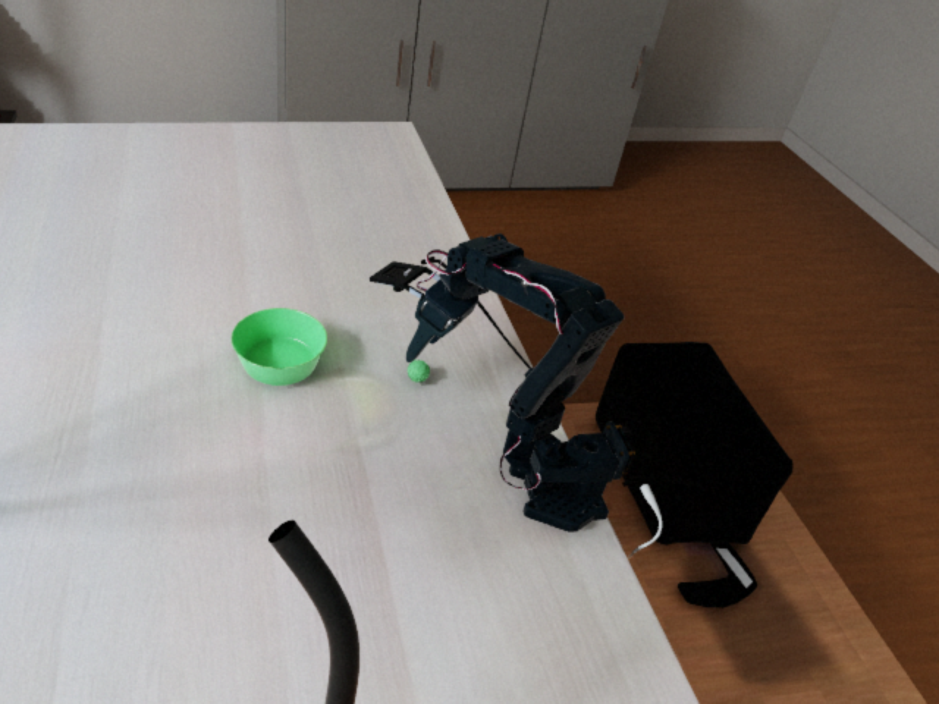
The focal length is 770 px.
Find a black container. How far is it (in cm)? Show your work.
Position in the image: (674, 409)
Endpoints: (638, 343), (745, 543)
Span in pixels = √((745 - 638)² + (543 - 343)²) = 227 px
Physical span ≈ 49.2 cm
Distance from the camera = focal length × physical span / span in pixels = 770 × 49.2 / 227 = 166.9 cm
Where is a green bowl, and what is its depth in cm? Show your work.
Position in the image: (285, 345)
Endpoints: (233, 346), (325, 346)
Span in pixels = 325 - 233 = 92 px
Physical span ≈ 11.0 cm
Distance from the camera = focal length × physical span / span in pixels = 770 × 11.0 / 92 = 92.1 cm
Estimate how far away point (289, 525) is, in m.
0.429
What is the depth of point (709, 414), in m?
1.635
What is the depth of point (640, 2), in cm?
241.8
